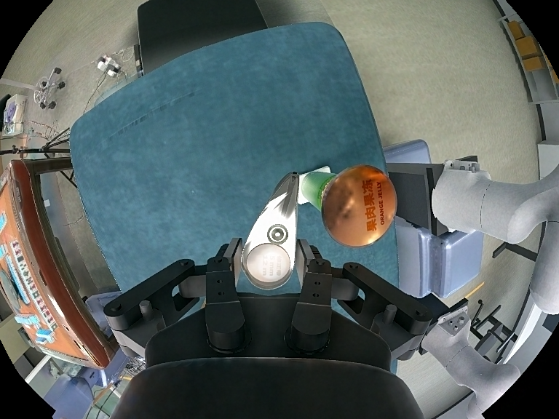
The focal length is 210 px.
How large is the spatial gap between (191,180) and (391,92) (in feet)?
4.285

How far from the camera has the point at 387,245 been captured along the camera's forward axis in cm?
44.0

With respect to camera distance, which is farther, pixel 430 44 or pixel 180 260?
pixel 430 44

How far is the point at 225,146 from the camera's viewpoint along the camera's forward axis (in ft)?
1.244

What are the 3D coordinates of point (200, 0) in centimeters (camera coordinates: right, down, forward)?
(-32.2, -85.4, 52.0)

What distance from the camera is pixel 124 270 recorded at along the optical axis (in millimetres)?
416

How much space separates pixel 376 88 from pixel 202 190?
1231 mm

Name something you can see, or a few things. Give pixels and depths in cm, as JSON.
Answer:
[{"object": "teardrop shaped correction tape", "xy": [258, 262], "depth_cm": 15.0}]

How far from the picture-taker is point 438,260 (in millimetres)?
467

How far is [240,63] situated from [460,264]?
751 millimetres

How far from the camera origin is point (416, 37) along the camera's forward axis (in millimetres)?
981

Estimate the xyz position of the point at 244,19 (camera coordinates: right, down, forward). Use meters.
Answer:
(-0.132, -0.710, 0.560)

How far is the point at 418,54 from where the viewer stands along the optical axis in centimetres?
101.3

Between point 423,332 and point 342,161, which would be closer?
point 423,332

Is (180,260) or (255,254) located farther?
(255,254)

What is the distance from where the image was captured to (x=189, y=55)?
0.333m

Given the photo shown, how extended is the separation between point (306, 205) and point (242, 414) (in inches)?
15.70

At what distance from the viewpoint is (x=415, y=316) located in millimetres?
64
